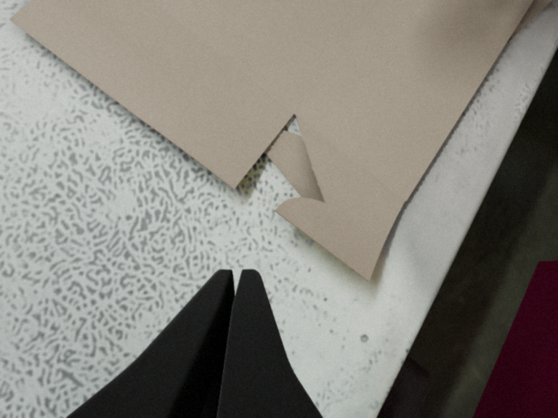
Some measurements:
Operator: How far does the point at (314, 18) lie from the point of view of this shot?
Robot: 23 centimetres
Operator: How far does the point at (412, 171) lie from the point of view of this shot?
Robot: 22 centimetres
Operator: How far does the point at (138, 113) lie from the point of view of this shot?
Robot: 19 centimetres
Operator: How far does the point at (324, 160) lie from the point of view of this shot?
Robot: 21 centimetres
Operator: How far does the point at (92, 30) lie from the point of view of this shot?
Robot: 19 centimetres
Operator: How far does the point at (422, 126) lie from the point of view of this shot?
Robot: 23 centimetres
